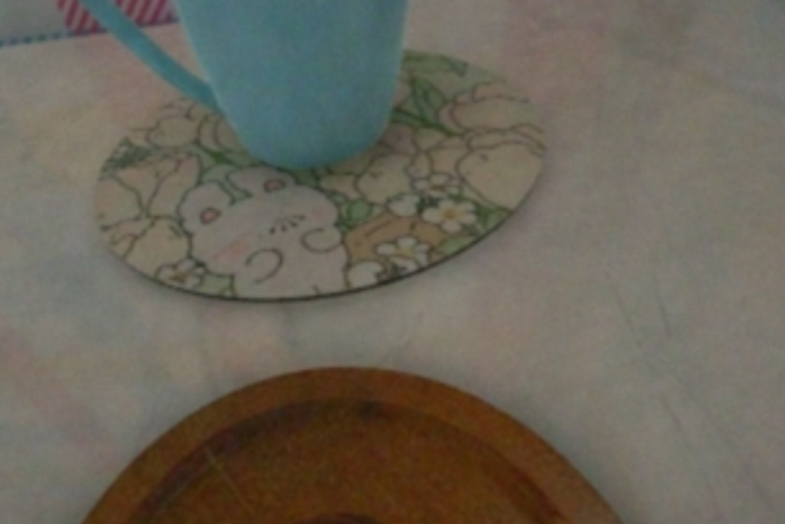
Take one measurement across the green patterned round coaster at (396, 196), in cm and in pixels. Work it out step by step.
Physical size ~ 17.0 cm
Opposite edges: (97, 227), (546, 138)
Size in the image = sqrt((546 - 97)**2 + (227 - 138)**2) = 458 px
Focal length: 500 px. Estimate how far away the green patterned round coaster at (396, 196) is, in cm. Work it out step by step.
Distance from the camera = focal length * physical size / size in the image = 500 * 17.0 / 458 = 18.6 cm
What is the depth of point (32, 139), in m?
0.25
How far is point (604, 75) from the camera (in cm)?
21.9
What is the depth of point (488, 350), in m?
0.13
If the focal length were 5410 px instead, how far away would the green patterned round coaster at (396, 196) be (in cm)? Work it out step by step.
Distance from the camera = focal length * physical size / size in the image = 5410 * 17.0 / 458 = 200.8 cm
